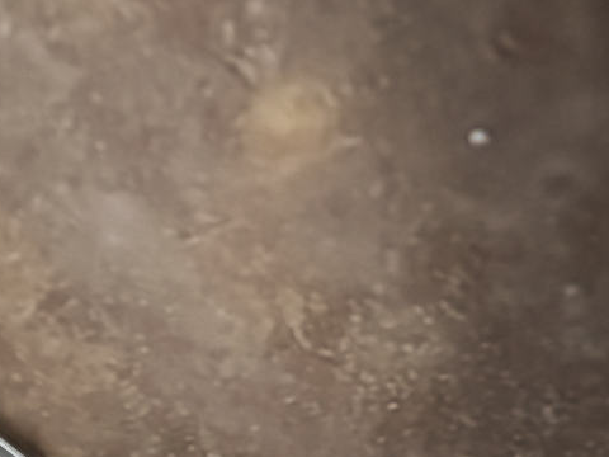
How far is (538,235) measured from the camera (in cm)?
19.0

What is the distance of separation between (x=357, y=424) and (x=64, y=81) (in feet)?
0.46

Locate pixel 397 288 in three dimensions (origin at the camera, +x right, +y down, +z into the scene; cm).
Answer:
(2.8, 1.8, 20.4)

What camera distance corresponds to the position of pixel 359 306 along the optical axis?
8.19 inches

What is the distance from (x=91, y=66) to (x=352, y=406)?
132 mm

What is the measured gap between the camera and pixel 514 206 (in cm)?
18.8

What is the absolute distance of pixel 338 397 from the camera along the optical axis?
224 mm

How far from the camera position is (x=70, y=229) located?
21.0 centimetres

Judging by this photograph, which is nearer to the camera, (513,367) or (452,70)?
(452,70)

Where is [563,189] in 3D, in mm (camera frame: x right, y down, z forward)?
(72, -11, 184)

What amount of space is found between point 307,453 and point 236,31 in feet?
0.47

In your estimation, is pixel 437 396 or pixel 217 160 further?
pixel 437 396

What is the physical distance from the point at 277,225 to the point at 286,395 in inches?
2.47

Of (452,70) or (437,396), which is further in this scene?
(437,396)

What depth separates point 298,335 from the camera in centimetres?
21.5

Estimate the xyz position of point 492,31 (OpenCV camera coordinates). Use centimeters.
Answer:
(4.7, -4.9, 16.9)

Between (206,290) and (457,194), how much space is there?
83 mm

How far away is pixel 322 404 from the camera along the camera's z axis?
22.6 centimetres

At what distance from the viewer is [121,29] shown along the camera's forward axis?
0.598 feet

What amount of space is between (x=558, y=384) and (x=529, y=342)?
1.9 centimetres

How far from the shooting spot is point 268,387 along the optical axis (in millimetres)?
226
